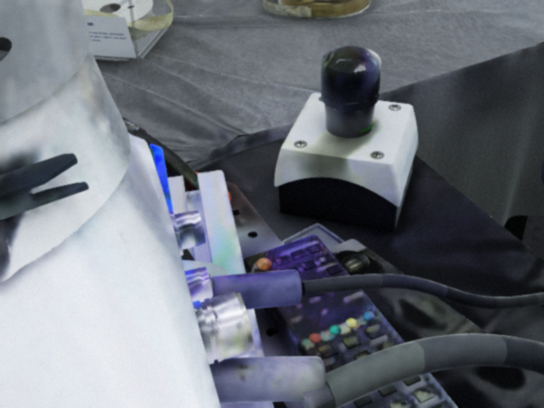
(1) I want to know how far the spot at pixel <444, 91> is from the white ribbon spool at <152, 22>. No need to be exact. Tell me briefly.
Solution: Straight line: 28 cm.
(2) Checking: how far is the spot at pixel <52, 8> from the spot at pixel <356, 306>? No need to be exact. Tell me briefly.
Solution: Best guess: 23 cm.
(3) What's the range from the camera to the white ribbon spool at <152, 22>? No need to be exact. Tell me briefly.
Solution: It's roughly 65 cm from the lens.
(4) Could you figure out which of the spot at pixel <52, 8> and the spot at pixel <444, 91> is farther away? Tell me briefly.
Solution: The spot at pixel <444, 91> sits farther back.
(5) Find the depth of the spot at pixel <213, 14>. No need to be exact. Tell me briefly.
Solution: It's 74 cm away.
